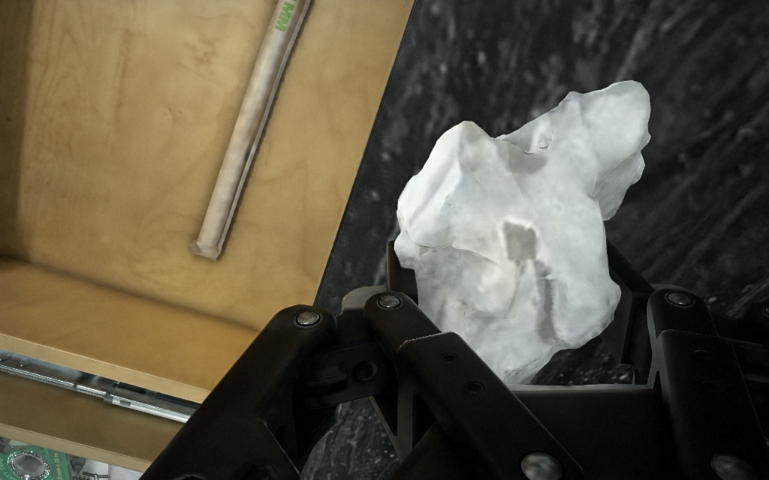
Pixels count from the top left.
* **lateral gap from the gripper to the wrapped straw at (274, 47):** Left by 10 cm
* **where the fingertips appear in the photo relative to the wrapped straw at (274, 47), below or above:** Below
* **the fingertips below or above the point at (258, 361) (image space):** Above
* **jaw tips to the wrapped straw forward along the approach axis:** 19 cm
